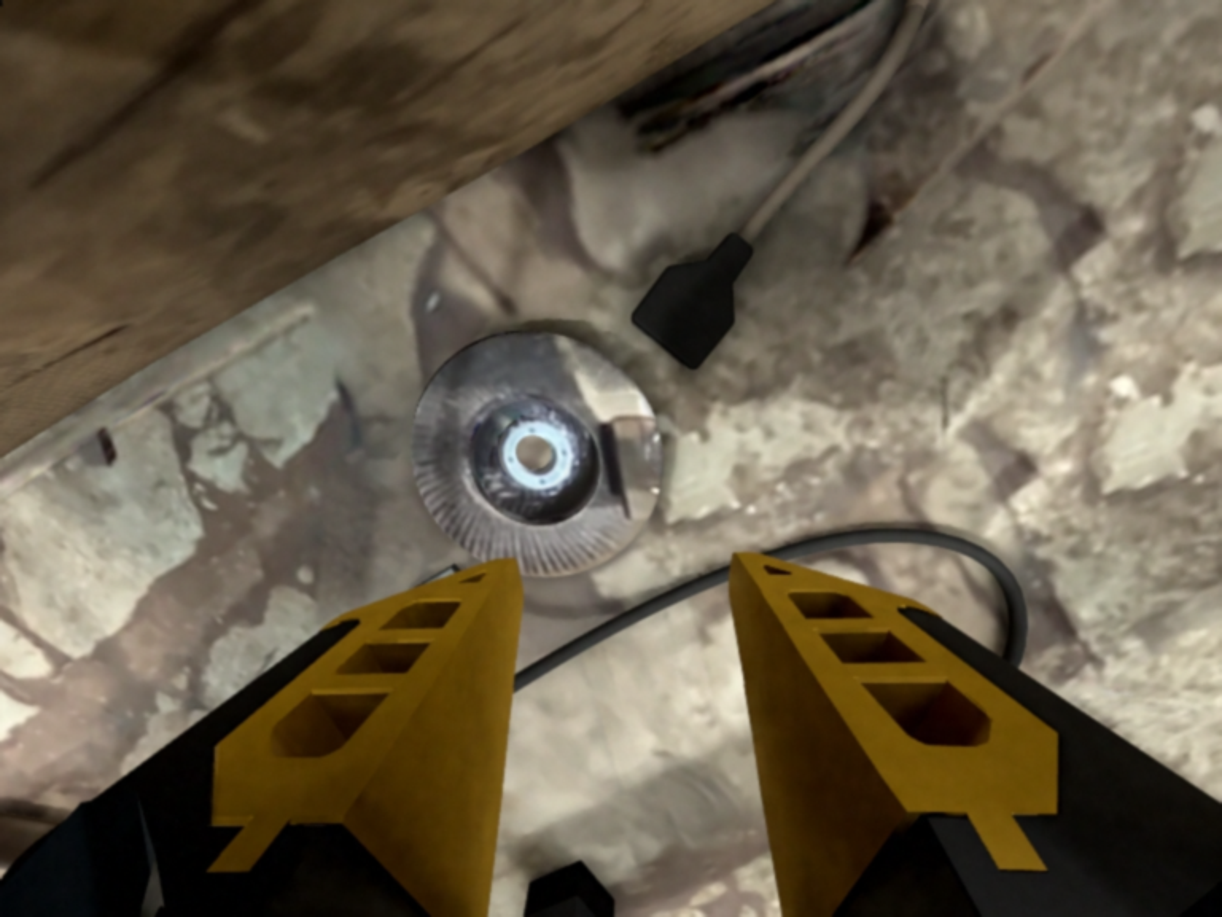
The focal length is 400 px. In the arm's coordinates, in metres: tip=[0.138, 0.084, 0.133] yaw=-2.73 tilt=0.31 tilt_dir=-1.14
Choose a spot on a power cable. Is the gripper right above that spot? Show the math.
Power cable: at (683, 330)
Going straight down, the gripper lands at: (625, 483)
Gap right in the picture ≈ 0.024 m
Gap up in the picture ≈ 0.060 m
Picture right, in the arm's axes = (cos(yaw), sin(yaw)) = (cos(-2.73), sin(-2.73)) = (-0.916, -0.400)
Picture up, in the arm's axes = (-sin(yaw), cos(yaw)) = (0.400, -0.916)
Move = gap right · picture right + gap up · picture up = 0.024 · (-0.916, -0.400) + 0.060 · (0.400, -0.916) = (0.002, -0.065) m
Target = tip + move = (0.138, 0.084) + (0.002, -0.065) = (0.140, 0.019) m
Distance to move = √(0.002² + (-0.065)²) = 0.065 m
Lined up (within 0.02 m)? 0.065 ≥ 0.02, so no
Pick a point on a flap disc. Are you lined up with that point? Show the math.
Flap disc: at (578, 521)
Going straight down, the gripper lands at: (625, 483)
Gap right in the picture ≈ -0.022 m
Gap up in the picture ≈ -0.017 m
Picture right, in the arm's axes = (cos(yaw), sin(yaw)) = (cos(-2.73), sin(-2.73)) = (-0.916, -0.400)
Picture up, in the arm's axes = (-sin(yaw), cos(yaw)) = (0.400, -0.916)
Move = gap right · picture right + gap up · picture up = -0.022 · (-0.916, -0.400) + (-0.017) · (0.400, -0.916) = (0.013, 0.024) m
Target = tip + move = (0.138, 0.084) + (0.013, 0.024) = (0.151, 0.108) m
Distance to move = √(0.013² + 0.024²) = 0.027 m
Lined up (within 0.02 m)? 0.027 ≥ 0.02, so no
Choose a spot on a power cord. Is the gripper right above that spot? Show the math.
Power cord: at (864, 535)
Going straight down, the gripper lands at: (625, 483)
Gap right in the picture ≈ 0.105 m
Gap up in the picture ≈ -0.031 m
Picture right, in the arm's axes = (cos(yaw), sin(yaw)) = (cos(-2.73), sin(-2.73)) = (-0.916, -0.400)
Picture up, in the arm's axes = (-sin(yaw), cos(yaw)) = (0.400, -0.916)
Move = gap right · picture right + gap up · picture up = 0.105 · (-0.916, -0.400) + (-0.031) · (0.400, -0.916) = (-0.109, -0.014) m
Target = tip + move = (0.138, 0.084) + (-0.109, -0.014) = (0.029, 0.070) m
Distance to move = √((-0.109)² + (-0.014)²) = 0.110 m
Lined up (within 0.02 m)? 0.110 ≥ 0.02, so no
